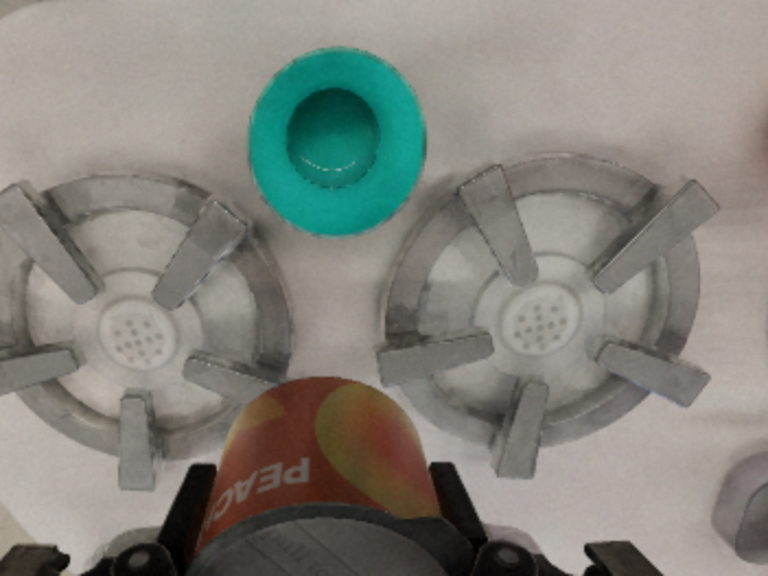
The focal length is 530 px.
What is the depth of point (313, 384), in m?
0.153
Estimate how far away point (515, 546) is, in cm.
11.4
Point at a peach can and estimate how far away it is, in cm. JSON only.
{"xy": [309, 441], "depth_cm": 12.8}
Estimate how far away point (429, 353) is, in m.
0.214
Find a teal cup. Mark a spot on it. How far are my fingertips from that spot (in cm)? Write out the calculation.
Where the fingertips would meet: pixel (321, 481), depth ≈ 16.3 cm
Teal cup: pixel (355, 165), depth ≈ 20.6 cm
Ahead = object depth − fingertip depth = 20.6 − 16.3 = 4.3 cm
Right of the fingertips ≈ 1.3 cm
Down from the fingertips ≈ -11.1 cm
Straight-line distance = √(ahead² + right² + down²) = √(4.3² + 1.3² + (-11.1)²) = 12.0 cm
